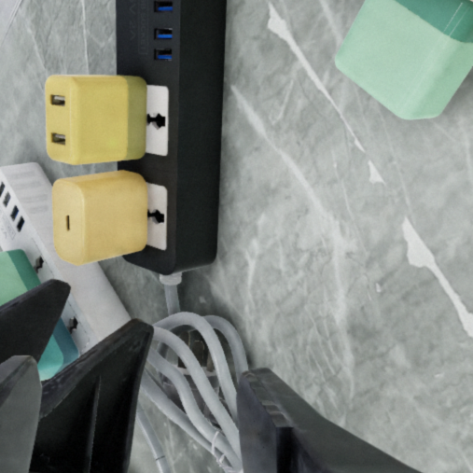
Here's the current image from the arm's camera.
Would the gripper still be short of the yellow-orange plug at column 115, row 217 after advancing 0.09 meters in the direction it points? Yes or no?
yes
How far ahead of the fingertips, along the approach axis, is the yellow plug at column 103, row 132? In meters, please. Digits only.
0.183
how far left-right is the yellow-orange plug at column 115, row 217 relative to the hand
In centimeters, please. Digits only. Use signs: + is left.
+2.3
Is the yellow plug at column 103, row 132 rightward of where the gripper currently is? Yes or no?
no
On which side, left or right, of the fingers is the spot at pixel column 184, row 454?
right
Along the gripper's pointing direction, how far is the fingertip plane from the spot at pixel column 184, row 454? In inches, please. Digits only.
4.7
